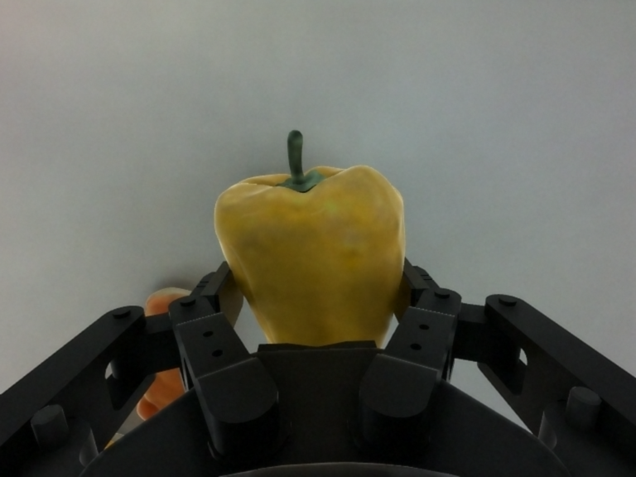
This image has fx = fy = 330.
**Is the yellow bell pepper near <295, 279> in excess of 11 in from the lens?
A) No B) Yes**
A)

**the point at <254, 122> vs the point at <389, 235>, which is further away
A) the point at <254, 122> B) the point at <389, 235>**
A)

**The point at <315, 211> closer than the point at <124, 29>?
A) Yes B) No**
A)

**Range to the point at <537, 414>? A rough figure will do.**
3 in

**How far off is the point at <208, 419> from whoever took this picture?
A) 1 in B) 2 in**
B)

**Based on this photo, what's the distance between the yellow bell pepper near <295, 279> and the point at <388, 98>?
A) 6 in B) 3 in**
A)

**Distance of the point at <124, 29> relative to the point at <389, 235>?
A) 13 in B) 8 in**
B)

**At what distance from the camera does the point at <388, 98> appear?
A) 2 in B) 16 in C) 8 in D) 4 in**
C)

